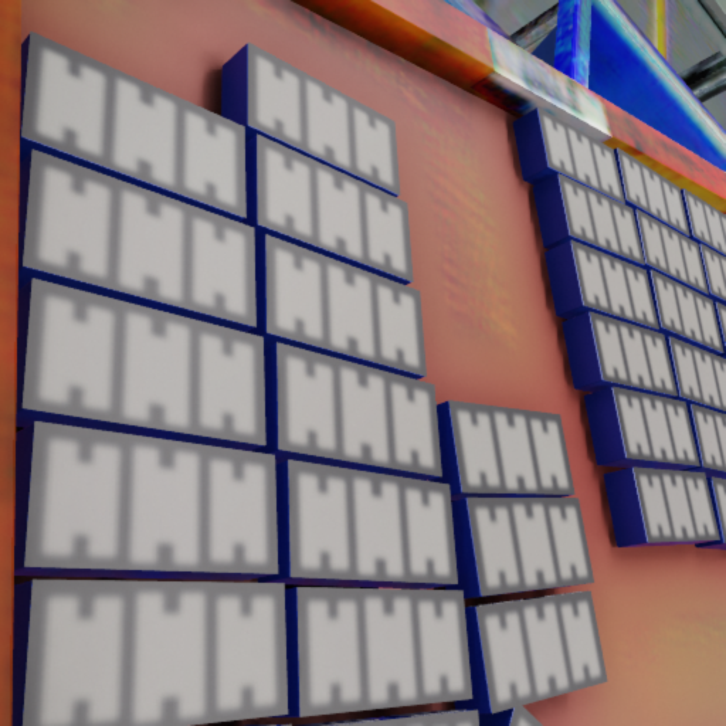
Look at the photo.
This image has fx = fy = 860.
From where this photo was taken, how far away is the blue block seen at (x=148, y=501)?
Answer:
0.130 metres
Estimate the camera's range to the spot at pixel (x=533, y=478).
Answer:
0.200 metres
Out of the spot at pixel (x=27, y=692) and the spot at pixel (x=141, y=87), which is closer in?
Answer:
the spot at pixel (x=27, y=692)
From this vantage point, how far off is the spot at pixel (x=489, y=112)?
Answer:
0.255 metres
how far is the blue block seen at (x=148, y=501) from the spot at pixel (x=141, y=87) in real life
Answer:
0.074 metres
Which is at less depth: the spot at pixel (x=685, y=189) or the spot at pixel (x=560, y=702)?
Answer:
the spot at pixel (x=560, y=702)
What's the z-distance of the spot at pixel (x=176, y=471) from the camera?
Answer:
0.135 metres
